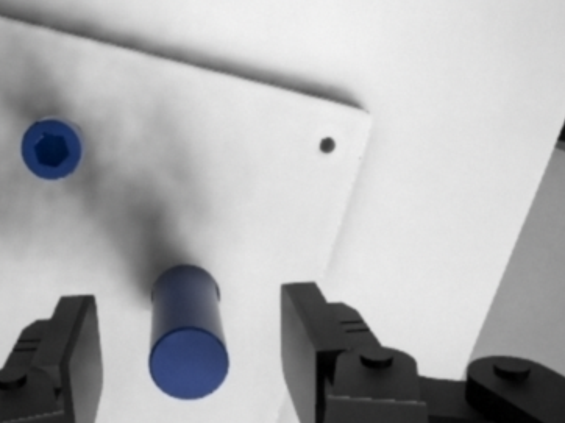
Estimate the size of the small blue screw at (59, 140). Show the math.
True size ≈ 1.4 cm
Edge pixels: (31, 170), (76, 124)
Size in the image = √((76 − 31)² + (170 − 124)²) = 64 px
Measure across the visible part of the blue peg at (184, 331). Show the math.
True size ≈ 1.5 cm
Edge pixels: (151, 331), (223, 331)
Size in the image = 223 − 151 = 72 px
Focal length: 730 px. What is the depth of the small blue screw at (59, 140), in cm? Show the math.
Depth = focal length × true size / size in the image = 730 × 1.4 / 64 = 16.0 cm
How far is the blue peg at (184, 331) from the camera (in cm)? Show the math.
Depth = focal length × true size / size in the image = 730 × 1.5 / 72 = 15.2 cm
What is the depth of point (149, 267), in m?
0.184
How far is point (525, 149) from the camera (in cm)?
18.4
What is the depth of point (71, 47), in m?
0.167
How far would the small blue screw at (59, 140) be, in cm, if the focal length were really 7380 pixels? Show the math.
Depth = focal length × true size / size in the image = 7380 × 1.4 / 64 = 161.4 cm
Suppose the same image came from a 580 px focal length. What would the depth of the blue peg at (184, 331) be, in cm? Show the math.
Depth = focal length × true size / size in the image = 580 × 1.5 / 72 = 12.1 cm
